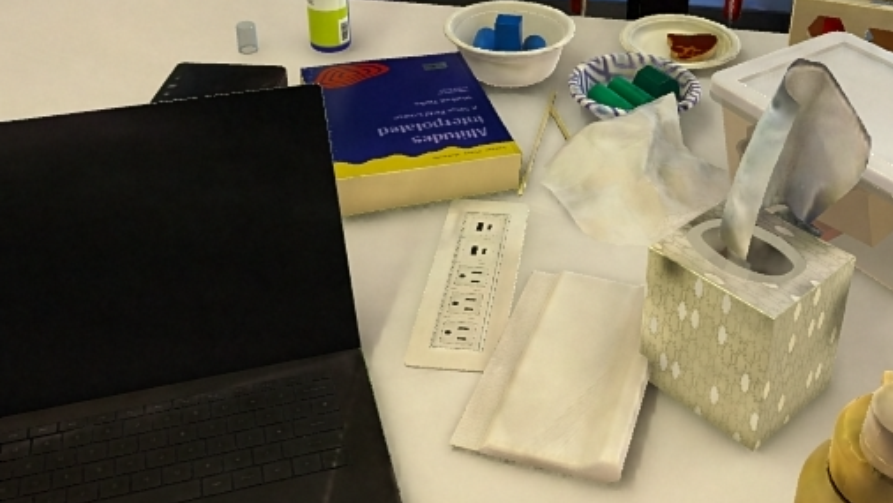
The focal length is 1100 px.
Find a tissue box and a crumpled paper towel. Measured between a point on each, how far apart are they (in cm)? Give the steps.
Tissue box: pixel (710, 323), depth ≈ 80.1 cm
Crumpled paper towel: pixel (623, 159), depth ≈ 111.1 cm
Gap in the image plane ≈ 11.8 cm
Depth gap = 111.1 - 80.1 = 31.0 cm
Total distance = √(gap in the image plane² + depth gap²) = √(11.8² + 31.0²) = 33.2 cm
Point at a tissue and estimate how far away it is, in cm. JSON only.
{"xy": [787, 159], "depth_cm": 85.6}
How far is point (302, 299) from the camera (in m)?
0.87
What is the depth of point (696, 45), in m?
1.38
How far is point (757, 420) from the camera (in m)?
0.80
